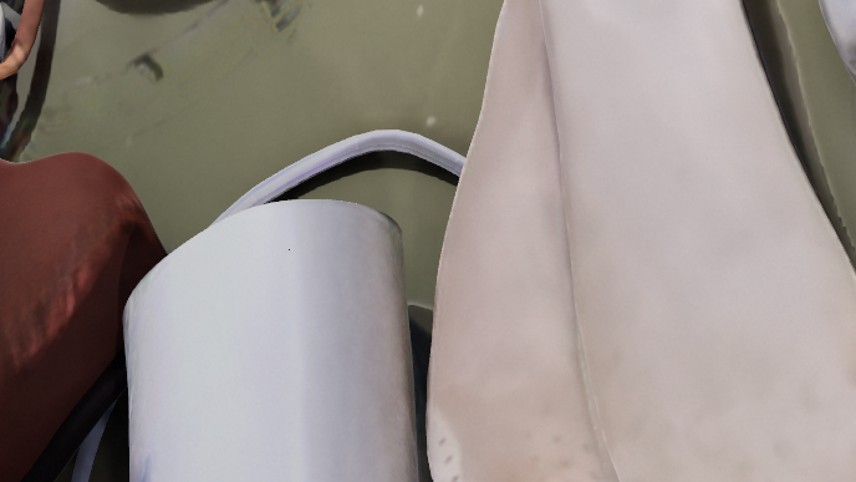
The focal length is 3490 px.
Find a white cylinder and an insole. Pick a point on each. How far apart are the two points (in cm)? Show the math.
White cylinder: pixel (239, 344), depth: about 88.7 cm
Insole: pixel (708, 253), depth: about 88.1 cm
Offset across the image: about 12.1 cm
Depth offset = 88.7 - 88.1 = 0.6 cm
Distance = sqrt(offset across the image^2 + depth offset^2) = sqrt(12.1^2 + 0.6^2) = 12.1 cm
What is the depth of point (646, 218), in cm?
88.7
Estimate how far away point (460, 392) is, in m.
0.895
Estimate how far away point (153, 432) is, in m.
0.897
